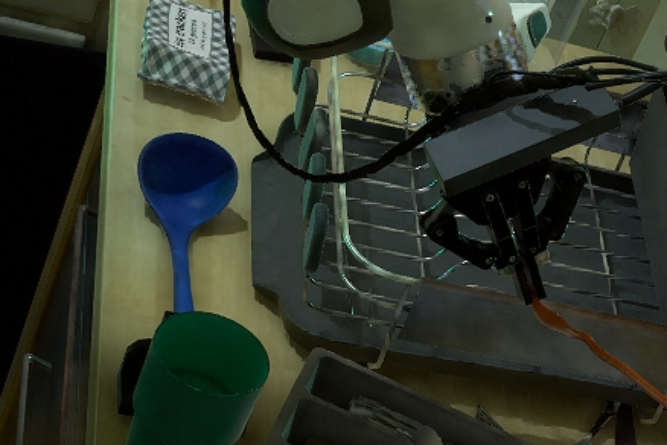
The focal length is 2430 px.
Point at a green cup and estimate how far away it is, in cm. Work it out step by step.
Position in the image: (183, 371)
Endpoints: (134, 392), (240, 435)
Size in pixels = √((240 - 134)² + (435 - 392)²) = 114 px
True size ≈ 8.2 cm
Depth = focal length × true size / size in pixels = 2430 × 8.2 / 114 = 174.8 cm
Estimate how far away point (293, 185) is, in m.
2.143
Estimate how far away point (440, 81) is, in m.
1.699
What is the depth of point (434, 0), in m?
1.665
